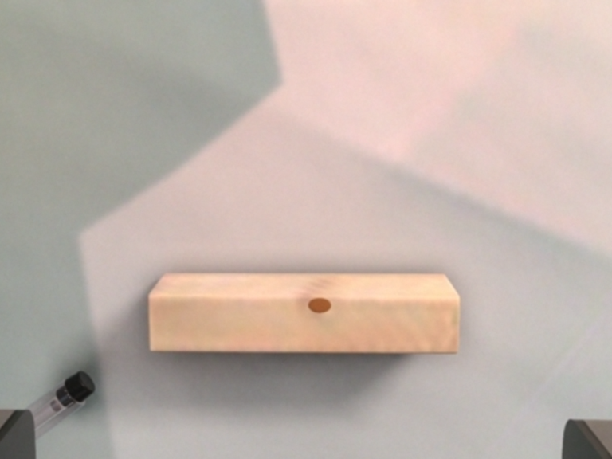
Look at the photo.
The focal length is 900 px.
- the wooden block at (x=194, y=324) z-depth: 21.7cm
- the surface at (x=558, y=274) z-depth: 24.1cm
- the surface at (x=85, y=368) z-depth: 24.6cm
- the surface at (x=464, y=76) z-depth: 23.2cm
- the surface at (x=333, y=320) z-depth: 21.6cm
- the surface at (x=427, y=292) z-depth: 21.8cm
